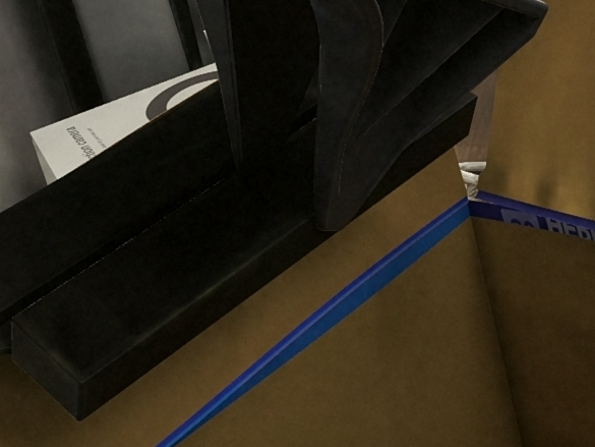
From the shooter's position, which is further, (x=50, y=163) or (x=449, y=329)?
(x=50, y=163)

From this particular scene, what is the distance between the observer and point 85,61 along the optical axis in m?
1.201

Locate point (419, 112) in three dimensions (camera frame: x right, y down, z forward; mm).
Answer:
(31, -29, 400)

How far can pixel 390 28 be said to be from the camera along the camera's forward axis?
0.339 metres

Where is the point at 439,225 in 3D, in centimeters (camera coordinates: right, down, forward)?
(4.8, 0.1, 53.0)

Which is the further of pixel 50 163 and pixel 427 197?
pixel 50 163

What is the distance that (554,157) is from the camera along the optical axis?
0.509 meters

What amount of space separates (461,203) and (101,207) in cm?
16.4

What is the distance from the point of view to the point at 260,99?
1.325 ft

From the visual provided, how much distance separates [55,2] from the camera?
3.862ft

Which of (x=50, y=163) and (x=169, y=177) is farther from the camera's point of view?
(x=50, y=163)

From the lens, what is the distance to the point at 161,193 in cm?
41.8

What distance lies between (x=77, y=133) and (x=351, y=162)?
0.732m

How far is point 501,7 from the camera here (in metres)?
0.367

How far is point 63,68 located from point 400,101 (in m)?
0.855

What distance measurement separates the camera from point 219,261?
0.388 meters

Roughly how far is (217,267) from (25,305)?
49 mm
